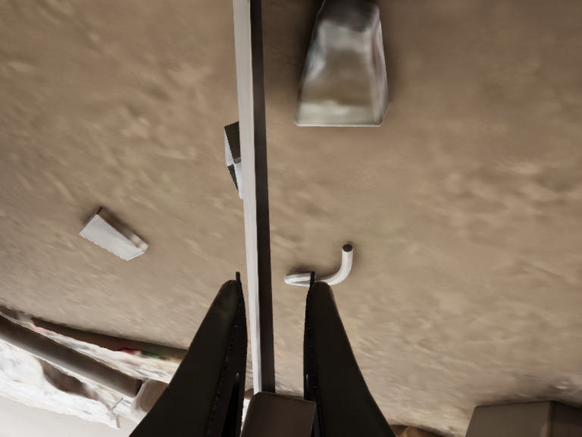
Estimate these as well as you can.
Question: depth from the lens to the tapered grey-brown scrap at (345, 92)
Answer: 22.6 cm

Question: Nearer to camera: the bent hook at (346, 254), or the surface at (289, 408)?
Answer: the surface at (289, 408)

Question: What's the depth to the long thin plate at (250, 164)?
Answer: 14.7 cm

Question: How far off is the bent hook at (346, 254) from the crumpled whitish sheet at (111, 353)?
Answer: 46.0 cm

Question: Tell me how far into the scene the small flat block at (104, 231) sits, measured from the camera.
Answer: 42.8 cm

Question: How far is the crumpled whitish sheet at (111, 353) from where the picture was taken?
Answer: 69.7 cm

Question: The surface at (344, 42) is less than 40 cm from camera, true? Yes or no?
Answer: yes

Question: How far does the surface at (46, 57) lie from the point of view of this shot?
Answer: 29.2 cm

